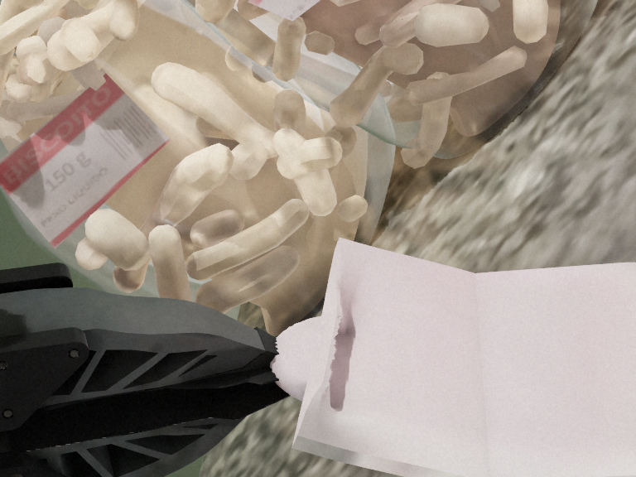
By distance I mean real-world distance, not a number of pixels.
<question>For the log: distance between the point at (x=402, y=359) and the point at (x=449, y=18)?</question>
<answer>9.7in</answer>
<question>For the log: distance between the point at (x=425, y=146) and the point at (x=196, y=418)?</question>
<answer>11.7in</answer>
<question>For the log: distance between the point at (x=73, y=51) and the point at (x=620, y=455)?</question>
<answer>13.4in</answer>
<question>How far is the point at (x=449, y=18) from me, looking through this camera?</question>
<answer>26.4in</answer>
